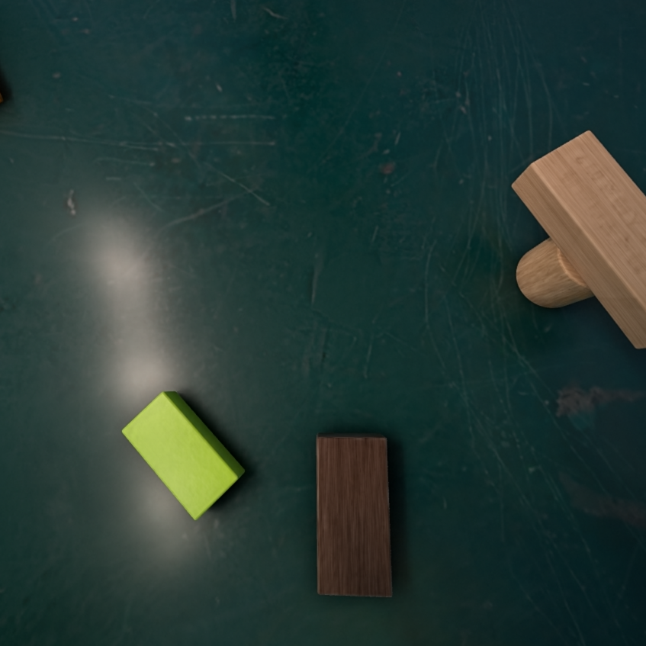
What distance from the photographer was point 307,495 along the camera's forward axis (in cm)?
15.1

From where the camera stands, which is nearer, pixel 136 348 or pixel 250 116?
pixel 136 348

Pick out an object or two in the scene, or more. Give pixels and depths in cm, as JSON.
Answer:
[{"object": "dark brown wood block", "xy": [341, 558], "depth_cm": 13.3}, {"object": "green block", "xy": [179, 456], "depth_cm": 14.1}, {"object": "natural wood cylinder block", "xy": [547, 261], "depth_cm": 14.5}]

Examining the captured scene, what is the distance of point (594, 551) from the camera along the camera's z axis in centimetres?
14.8

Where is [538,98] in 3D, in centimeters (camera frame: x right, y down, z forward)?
(10.6, -11.1, 18.5)

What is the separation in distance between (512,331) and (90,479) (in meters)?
0.202

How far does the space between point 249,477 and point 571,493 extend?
0.447 feet

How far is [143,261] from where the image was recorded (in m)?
0.170

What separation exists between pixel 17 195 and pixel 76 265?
54 millimetres

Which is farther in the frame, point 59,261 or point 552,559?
point 59,261

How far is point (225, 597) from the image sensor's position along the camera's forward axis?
0.143 metres

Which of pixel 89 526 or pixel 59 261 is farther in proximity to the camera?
pixel 59 261

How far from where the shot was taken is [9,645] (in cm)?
13.9

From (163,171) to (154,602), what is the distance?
202 millimetres

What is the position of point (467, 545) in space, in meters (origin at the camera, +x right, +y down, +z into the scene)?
(0.059, 0.093, 0.148)

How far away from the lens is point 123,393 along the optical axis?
0.158 m

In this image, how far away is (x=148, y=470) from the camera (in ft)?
0.499

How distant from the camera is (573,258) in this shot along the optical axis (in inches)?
5.29
